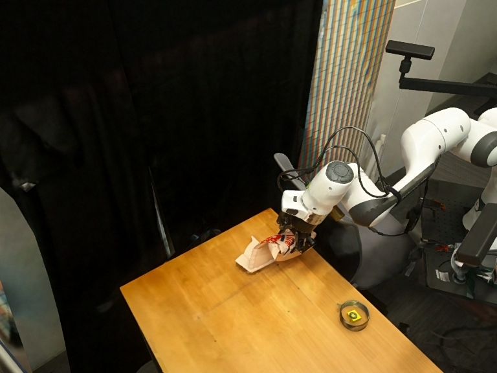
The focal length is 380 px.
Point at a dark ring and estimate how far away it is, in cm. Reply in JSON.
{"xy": [358, 304], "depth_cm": 112.3}
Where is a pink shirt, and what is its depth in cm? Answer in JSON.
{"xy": [259, 256], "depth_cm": 119.9}
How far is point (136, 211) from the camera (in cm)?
131.5
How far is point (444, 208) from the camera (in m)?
1.592
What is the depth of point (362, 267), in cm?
166.2
